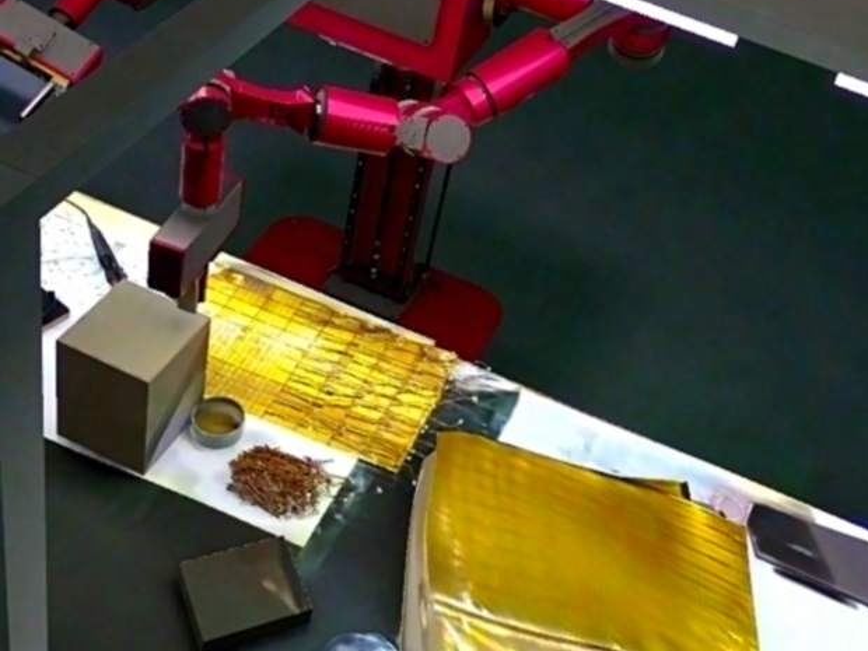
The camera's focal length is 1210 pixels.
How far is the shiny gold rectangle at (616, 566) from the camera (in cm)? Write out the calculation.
Physical size ≈ 44.0 cm
Endpoints: (428, 505), (754, 612)
Size in pixels = √((754 - 428)² + (612 - 505)²) = 343 px
Depth = focal length · physical size / size in pixels = 1210 · 44.0 / 343 = 155.2 cm
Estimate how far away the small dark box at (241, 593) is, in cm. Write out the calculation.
Physical size ≈ 13.3 cm
Endpoints: (187, 610), (299, 576)
Size in pixels = √((299 - 187)² + (610 - 576)²) = 117 px
Depth = focal length · physical size / size in pixels = 1210 · 13.3 / 117 = 137.5 cm
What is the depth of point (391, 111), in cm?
148.5
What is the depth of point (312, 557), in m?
1.531
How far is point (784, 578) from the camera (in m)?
1.668
